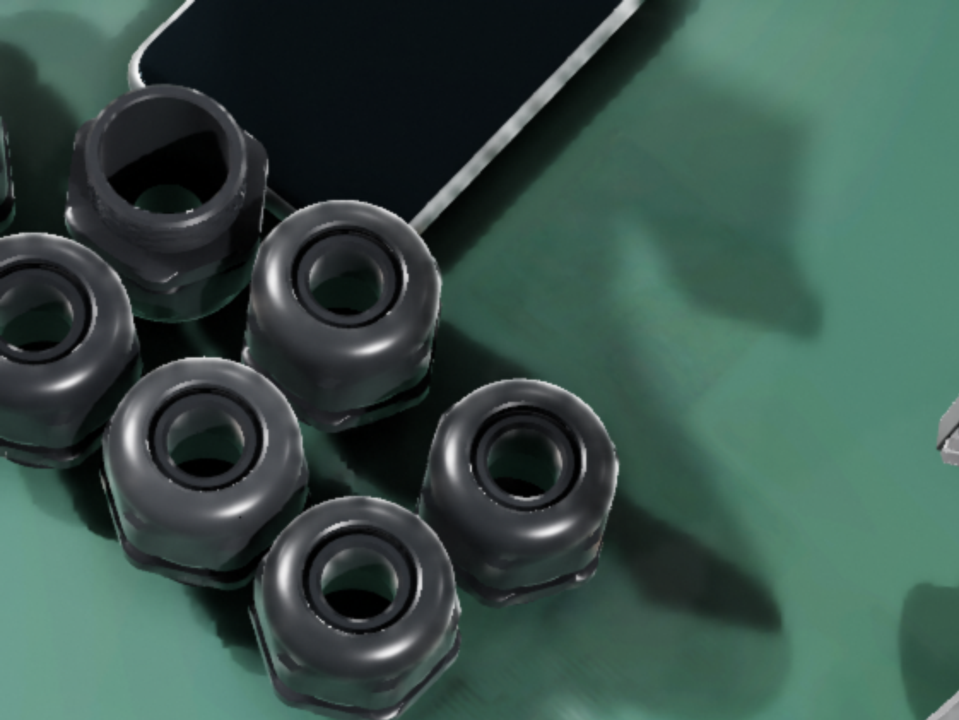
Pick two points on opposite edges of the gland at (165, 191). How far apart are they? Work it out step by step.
Physical size ≈ 4.3 cm
Edges: (154, 290), (178, 85)
Apparent size = √((178 − 154)² + (290 − 85)²) = 206 px
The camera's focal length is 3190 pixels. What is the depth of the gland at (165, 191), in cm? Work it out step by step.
Depth = focal length × physical size ÷ apparent size = 3190 × 4.3 ÷ 206 = 66.6 cm
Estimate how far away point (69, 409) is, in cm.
64.5
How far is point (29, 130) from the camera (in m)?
0.704
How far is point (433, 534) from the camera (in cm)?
64.6
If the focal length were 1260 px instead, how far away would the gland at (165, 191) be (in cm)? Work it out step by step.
Depth = focal length × physical size ÷ apparent size = 1260 × 4.3 ÷ 206 = 26.3 cm
